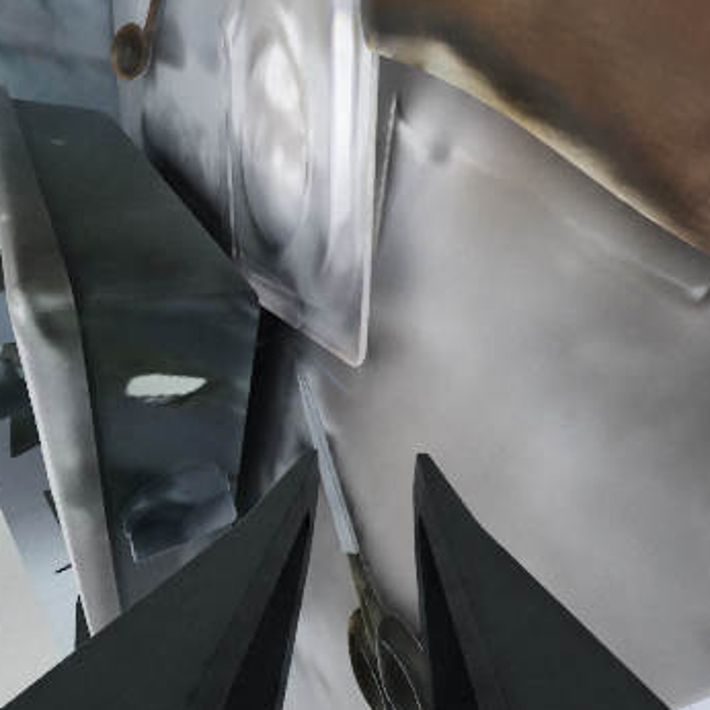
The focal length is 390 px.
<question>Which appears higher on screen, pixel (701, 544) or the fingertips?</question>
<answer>the fingertips</answer>
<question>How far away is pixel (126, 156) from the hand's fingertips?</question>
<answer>0.32 m</answer>
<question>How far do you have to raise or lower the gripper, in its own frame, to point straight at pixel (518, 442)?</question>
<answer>down 0.01 m</answer>
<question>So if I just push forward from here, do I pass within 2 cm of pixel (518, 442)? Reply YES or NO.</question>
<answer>NO</answer>
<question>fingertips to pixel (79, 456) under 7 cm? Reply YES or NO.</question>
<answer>NO</answer>
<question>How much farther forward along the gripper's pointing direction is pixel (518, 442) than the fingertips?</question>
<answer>0.02 m</answer>
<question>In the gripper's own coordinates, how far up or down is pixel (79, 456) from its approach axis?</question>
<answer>down 0.05 m</answer>
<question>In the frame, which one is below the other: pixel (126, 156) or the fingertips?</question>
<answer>the fingertips</answer>
